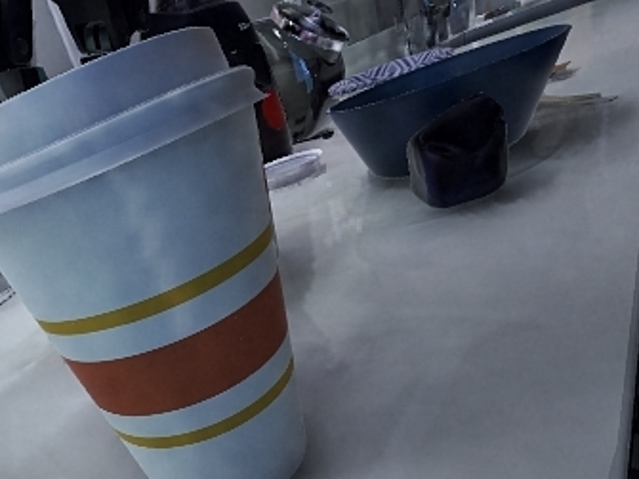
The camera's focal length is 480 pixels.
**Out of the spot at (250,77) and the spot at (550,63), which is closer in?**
The spot at (250,77), it seems.

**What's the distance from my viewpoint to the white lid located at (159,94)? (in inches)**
The depth is 4.0 inches.

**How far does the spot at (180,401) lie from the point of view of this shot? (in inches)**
It's roughly 4.6 inches from the lens.

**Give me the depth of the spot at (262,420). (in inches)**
Somewhere near 5.2 inches.

